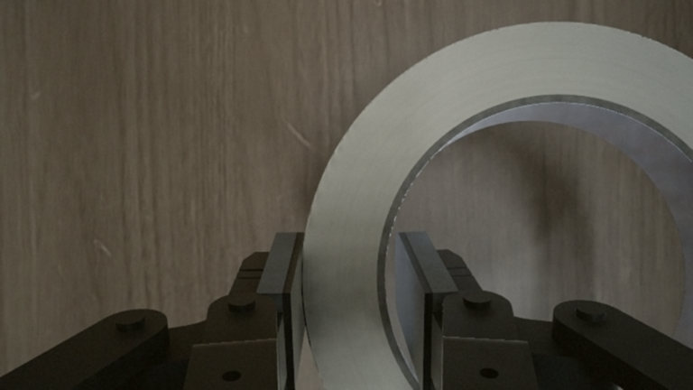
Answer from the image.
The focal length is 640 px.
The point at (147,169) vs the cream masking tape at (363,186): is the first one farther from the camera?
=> Yes.
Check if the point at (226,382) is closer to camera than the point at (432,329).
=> Yes.
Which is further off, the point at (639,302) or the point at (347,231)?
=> point at (639,302)
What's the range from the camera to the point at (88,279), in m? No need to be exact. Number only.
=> 0.25
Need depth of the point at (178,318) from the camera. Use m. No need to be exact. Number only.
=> 0.25
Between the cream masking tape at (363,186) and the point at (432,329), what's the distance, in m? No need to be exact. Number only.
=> 0.04
